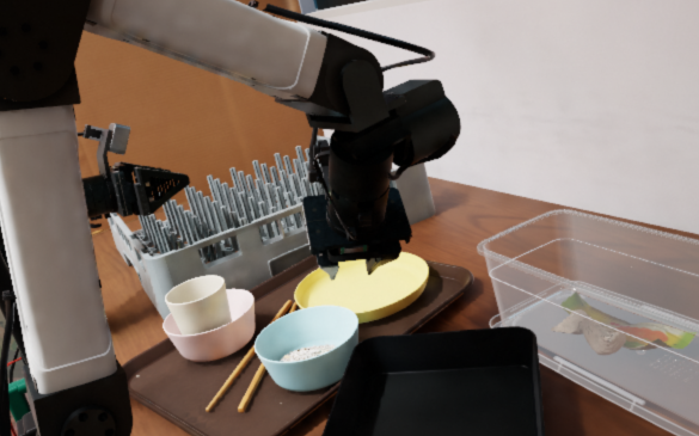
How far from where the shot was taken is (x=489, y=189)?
3.955 ft

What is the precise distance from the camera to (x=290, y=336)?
782mm

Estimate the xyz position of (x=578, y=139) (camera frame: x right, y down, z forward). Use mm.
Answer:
(341, -117, 979)

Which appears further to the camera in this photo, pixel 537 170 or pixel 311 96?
pixel 537 170

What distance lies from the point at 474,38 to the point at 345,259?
59.9 cm

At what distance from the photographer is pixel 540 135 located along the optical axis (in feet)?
3.427

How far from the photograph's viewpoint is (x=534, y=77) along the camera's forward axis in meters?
1.012

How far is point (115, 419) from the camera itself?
475 millimetres

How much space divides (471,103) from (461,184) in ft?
0.568

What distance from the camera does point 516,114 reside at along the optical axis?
107.4 centimetres

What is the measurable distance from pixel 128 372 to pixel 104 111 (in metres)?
0.824

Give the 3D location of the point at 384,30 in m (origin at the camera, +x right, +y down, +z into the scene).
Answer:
(0.070, -0.377, 1.319)

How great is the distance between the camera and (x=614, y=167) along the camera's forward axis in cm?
94.0

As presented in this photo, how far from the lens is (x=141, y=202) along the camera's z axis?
91.4 cm

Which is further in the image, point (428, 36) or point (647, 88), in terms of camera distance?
point (428, 36)

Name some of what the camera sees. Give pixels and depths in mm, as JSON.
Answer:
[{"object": "white cup", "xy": [207, 311], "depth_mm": 786}, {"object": "clear plastic container", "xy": [686, 433], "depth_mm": 527}, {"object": "wooden chopstick", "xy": [250, 352], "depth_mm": 799}, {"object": "light blue bowl", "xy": [299, 376], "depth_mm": 687}, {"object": "pinkish white bowl", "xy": [195, 347], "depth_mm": 795}]

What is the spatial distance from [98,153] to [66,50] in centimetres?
57.2

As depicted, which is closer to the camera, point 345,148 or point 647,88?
point 345,148
